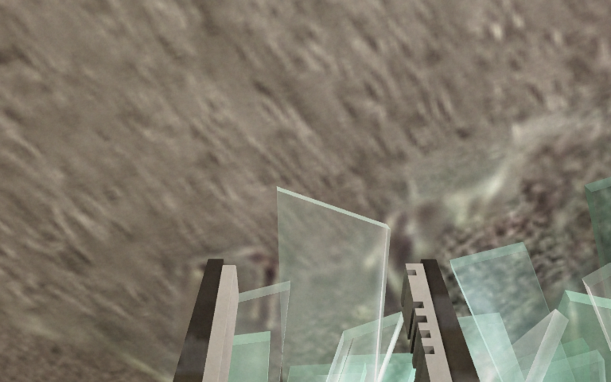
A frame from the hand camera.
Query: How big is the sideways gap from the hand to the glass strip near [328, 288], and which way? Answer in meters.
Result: right 0.002 m
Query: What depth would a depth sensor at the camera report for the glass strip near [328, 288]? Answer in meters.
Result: 0.150 m
